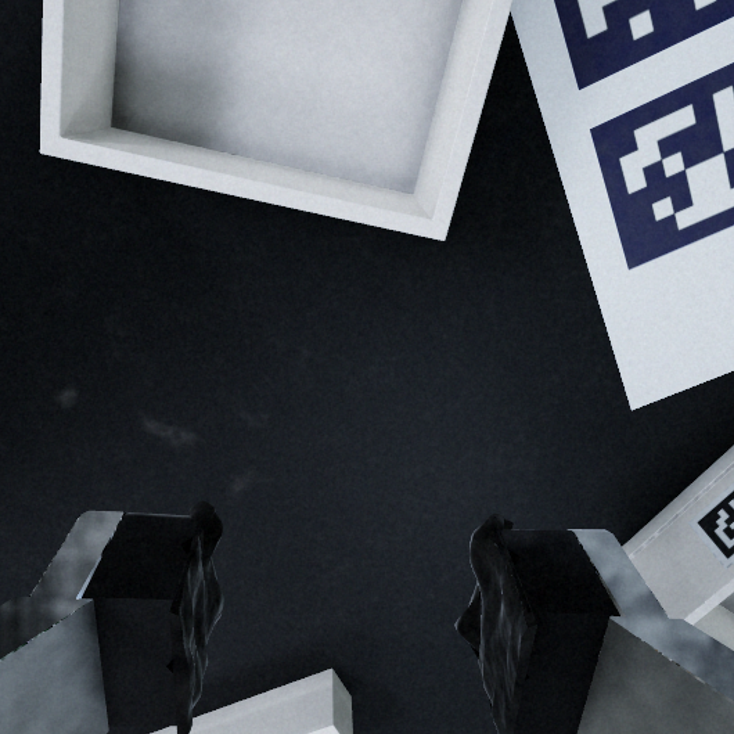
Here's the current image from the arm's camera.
The camera is separated from the spot at (438, 241) by 0.213 m.
Along the camera's viewing axis, the spot at (0, 514) is 0.244 m out.
The camera's distance to the spot at (42, 514) comes out to 0.245 m.
The nearer to the camera, of the spot at (305, 14) and the spot at (657, 348), is the spot at (305, 14).
Straight-line distance, the spot at (157, 105) to the spot at (305, 14): 0.049 m.
The scene depth at the spot at (679, 356) is 0.234 m.
